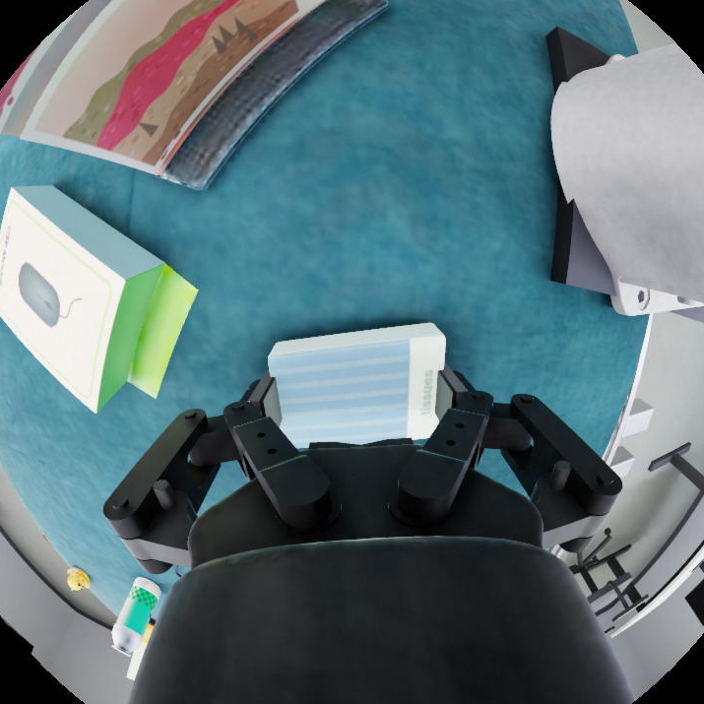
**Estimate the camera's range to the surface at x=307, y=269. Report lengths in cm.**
14.4 centimeters

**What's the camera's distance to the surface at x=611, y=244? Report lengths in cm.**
11.2 centimeters

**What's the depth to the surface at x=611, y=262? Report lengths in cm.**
12.1 centimeters

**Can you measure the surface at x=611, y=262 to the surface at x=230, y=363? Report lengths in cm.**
22.0 centimeters

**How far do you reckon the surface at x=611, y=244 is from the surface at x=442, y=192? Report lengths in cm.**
9.5 centimeters

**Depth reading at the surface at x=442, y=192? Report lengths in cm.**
13.2 centimeters

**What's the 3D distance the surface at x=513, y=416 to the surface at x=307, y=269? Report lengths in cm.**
11.2 centimeters

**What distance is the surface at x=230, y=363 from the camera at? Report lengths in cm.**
15.9 centimeters

